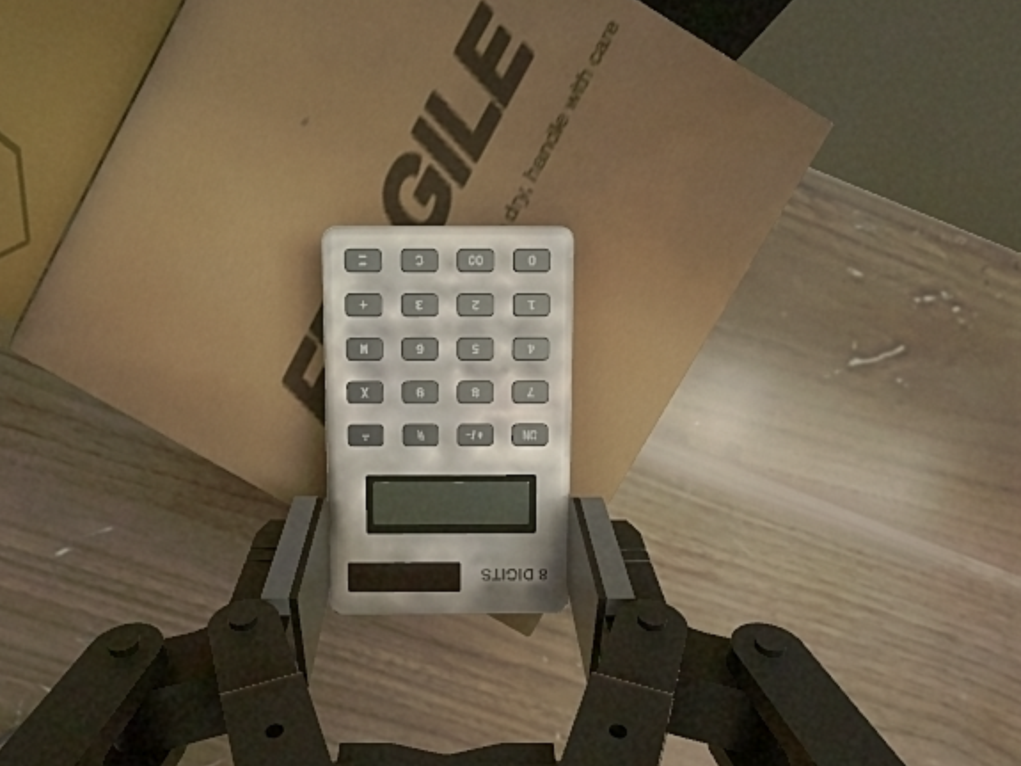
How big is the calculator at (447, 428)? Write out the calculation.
True size ≈ 8.5 cm
Edges: (447, 226), (447, 613)
Size in the image = 613 - 226 = 387 px
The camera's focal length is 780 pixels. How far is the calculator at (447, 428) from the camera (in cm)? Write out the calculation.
Depth = focal length × true size / size in the image = 780 × 8.5 / 387 = 17.1 cm
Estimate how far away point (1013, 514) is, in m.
0.293
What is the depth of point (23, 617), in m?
0.290
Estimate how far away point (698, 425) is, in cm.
28.7
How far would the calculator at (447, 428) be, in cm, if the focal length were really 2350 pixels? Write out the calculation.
Depth = focal length × true size / size in the image = 2350 × 8.5 / 387 = 51.6 cm
